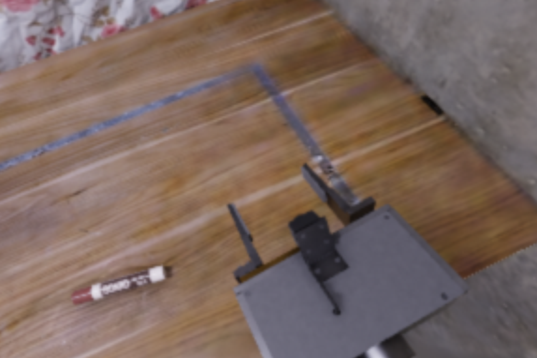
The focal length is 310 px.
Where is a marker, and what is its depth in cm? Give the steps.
Pixel: (133, 280)
Edges: (92, 293), (164, 271)
Size in pixels = √((164 - 92)² + (293 - 271)²) = 75 px
Actual size ≈ 9.8 cm
Distance from the camera = focal length · actual size / size in pixels = 310 · 9.8 / 75 = 40.5 cm
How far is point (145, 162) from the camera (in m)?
0.531
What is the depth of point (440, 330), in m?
0.784
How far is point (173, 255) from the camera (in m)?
0.444
